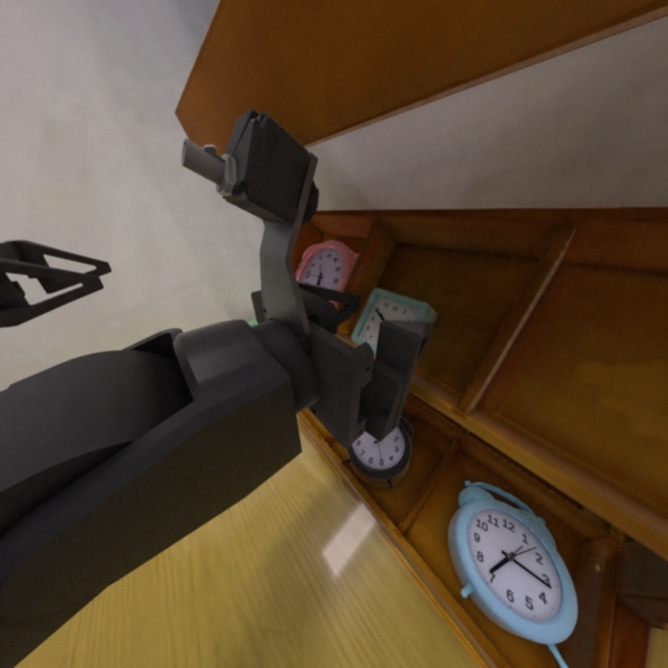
How much deeper does the blue round alarm clock near <518, 571> sit in the image than pixel <298, 164>? Measure in inches.
approximately 4.0 inches
What depth would a depth sensor at the camera report for pixel <92, 369>? Measure in inches.
approximately 3.0 inches
What's the z-distance of pixel <635, 290> from the camera? Measure in inches.
approximately 4.6 inches
